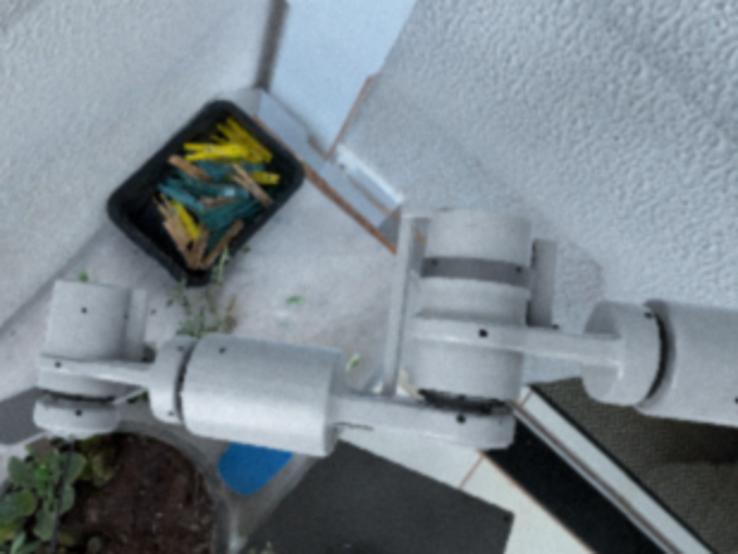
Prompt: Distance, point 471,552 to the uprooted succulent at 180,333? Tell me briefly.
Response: roughly 36.9 inches

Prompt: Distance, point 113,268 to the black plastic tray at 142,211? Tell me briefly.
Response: roughly 3.5 inches

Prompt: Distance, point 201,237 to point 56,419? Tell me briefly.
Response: roughly 17.6 inches

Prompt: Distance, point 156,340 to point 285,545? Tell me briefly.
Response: roughly 26.6 inches

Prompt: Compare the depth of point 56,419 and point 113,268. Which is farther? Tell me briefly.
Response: The more distant is point 113,268.

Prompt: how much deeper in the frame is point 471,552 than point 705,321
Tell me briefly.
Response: About 39.0 inches further away.

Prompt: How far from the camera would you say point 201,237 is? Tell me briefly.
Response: Looks like 32.4 inches.

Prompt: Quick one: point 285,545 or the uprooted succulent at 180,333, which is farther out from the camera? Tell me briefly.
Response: My answer is point 285,545.

